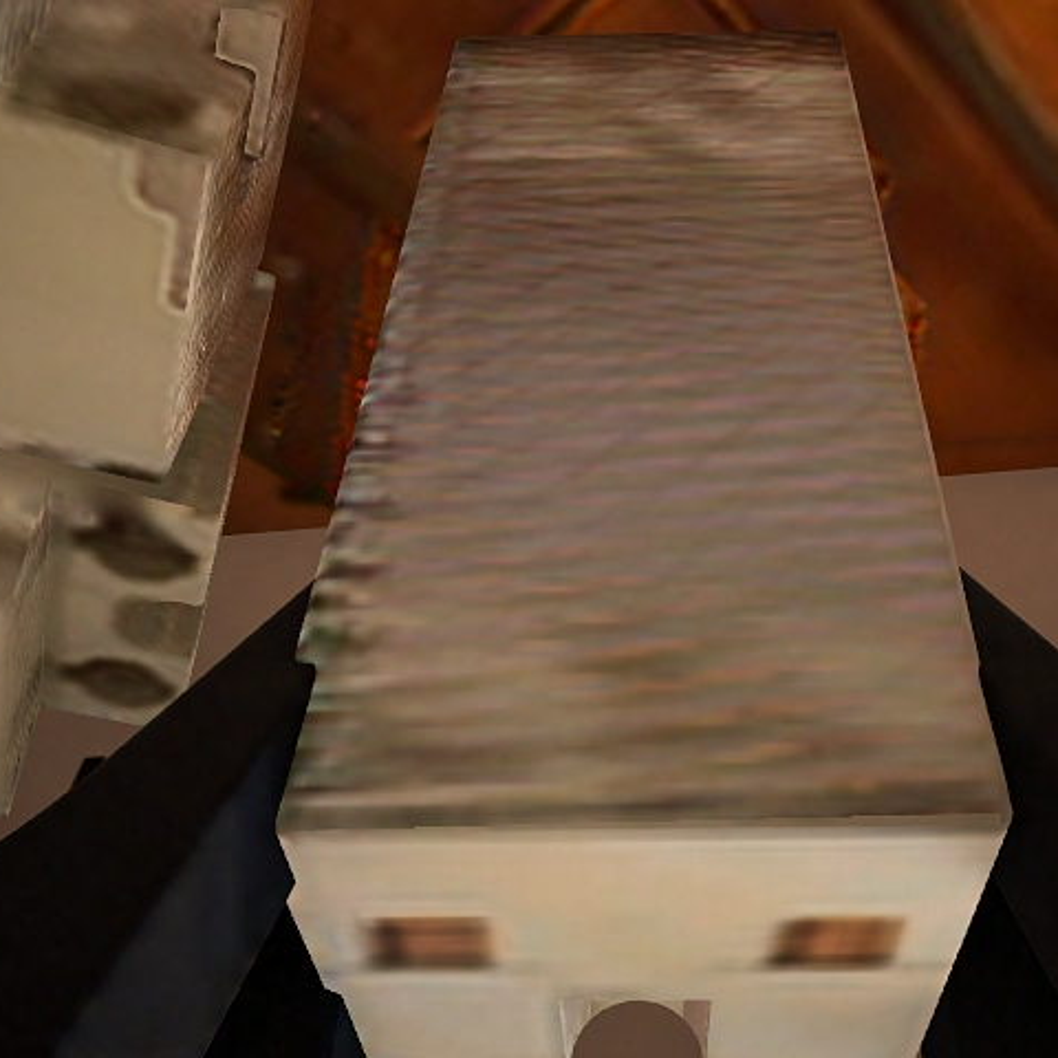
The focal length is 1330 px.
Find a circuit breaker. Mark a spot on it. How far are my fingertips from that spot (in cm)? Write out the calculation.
Where the fingertips would meet: at (643, 627), depth ~ 9.1 cm
Circuit breaker: at (596, 318), depth ~ 8.9 cm
Ahead = object depth - fingertip depth = 8.9 - 9.1 = -0.2 cm
Right of the fingertips ~ -0.3 cm
Down from the fingertips ~ -2.1 cm
Distance = sqrt(ahead**2 + right**2 + down**2) = sqrt((-0.2)**2 + (-0.3)**2 + (-2.1)**2) = 2.1 cm
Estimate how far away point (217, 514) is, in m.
0.12
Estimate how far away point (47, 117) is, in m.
0.09
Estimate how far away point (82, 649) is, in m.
0.13
